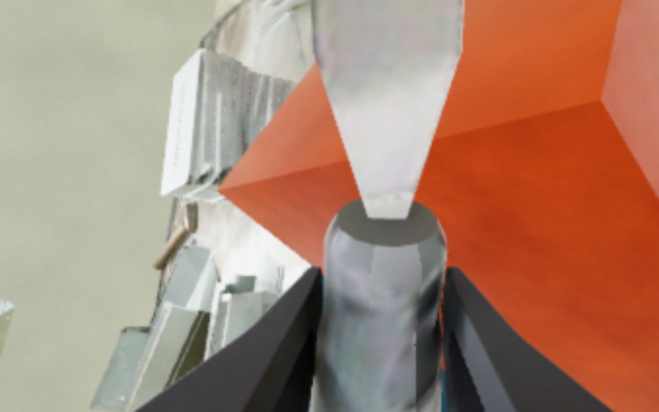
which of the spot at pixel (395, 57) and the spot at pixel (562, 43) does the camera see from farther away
The spot at pixel (562, 43)

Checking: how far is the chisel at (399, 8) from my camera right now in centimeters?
About 7.5 cm

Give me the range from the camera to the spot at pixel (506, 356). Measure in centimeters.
About 6.9 cm

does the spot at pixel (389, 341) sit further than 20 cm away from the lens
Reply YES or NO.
NO

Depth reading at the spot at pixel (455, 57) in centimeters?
About 7.8 cm

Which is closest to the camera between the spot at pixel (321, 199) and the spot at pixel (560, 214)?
The spot at pixel (560, 214)

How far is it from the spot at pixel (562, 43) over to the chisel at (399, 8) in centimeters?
About 8.7 cm

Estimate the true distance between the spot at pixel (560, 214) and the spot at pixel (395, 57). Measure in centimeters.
About 10.6 cm

